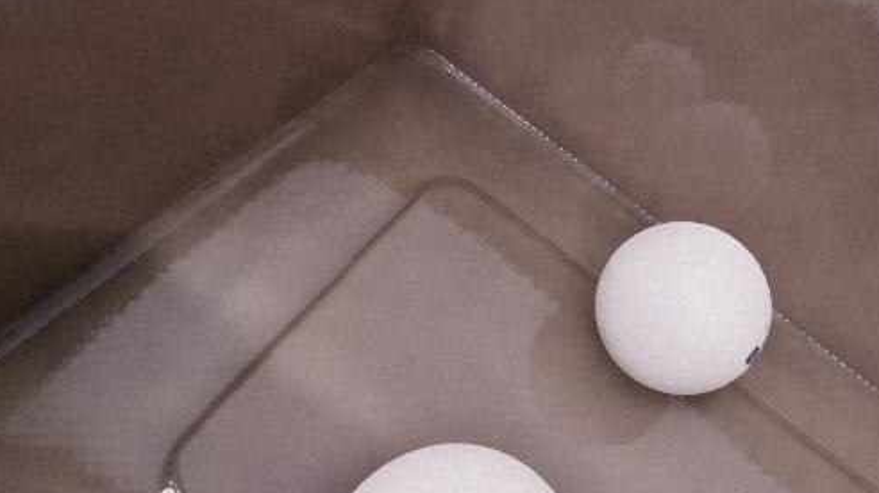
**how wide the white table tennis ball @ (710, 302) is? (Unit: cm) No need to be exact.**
4

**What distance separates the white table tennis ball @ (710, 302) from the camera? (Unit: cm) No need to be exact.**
14

